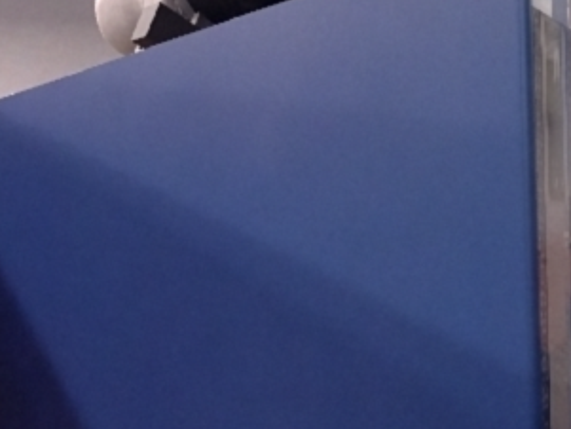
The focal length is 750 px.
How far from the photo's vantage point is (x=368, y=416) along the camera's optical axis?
0.189 m

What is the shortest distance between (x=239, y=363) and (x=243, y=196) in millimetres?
49

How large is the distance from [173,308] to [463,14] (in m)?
0.121

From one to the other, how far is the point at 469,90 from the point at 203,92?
0.086 m

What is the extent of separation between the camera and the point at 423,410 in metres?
0.179

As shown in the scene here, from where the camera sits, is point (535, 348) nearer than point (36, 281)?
Yes

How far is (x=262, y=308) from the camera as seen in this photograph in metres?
0.213

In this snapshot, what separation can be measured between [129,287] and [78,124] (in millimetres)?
65

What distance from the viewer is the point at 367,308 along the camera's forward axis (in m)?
0.191

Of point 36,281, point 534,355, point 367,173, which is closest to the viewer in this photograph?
point 534,355

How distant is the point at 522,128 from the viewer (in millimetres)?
169

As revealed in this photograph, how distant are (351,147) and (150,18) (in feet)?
1.133

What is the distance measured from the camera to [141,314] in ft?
0.805

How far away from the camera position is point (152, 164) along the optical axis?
245 millimetres

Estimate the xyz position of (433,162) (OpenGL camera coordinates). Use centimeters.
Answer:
(3.5, 1.2, -18.1)

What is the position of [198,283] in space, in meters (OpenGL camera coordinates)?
(-0.027, -0.021, -0.229)

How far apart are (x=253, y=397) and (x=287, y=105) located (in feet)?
0.274

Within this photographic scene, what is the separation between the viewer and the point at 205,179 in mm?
229

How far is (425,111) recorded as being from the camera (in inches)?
7.23

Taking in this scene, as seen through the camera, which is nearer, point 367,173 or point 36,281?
point 367,173

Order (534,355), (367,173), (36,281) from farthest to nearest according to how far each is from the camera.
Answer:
1. (36,281)
2. (367,173)
3. (534,355)

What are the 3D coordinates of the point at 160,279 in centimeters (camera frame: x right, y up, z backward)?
(-4.1, -2.1, -24.0)
